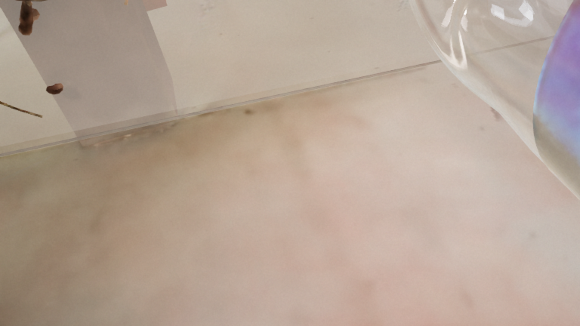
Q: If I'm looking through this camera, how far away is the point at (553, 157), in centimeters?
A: The point at (553, 157) sits about 12.7 cm away.
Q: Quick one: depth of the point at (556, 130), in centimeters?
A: The camera is 11.9 cm from the point at (556, 130).
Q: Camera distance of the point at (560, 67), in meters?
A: The camera is 0.112 m from the point at (560, 67).
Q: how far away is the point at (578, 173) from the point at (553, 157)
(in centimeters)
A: They're about 1.0 cm apart.
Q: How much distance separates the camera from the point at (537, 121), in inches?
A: I'd estimate 5.0 in.
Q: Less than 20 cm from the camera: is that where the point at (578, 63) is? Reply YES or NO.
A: YES
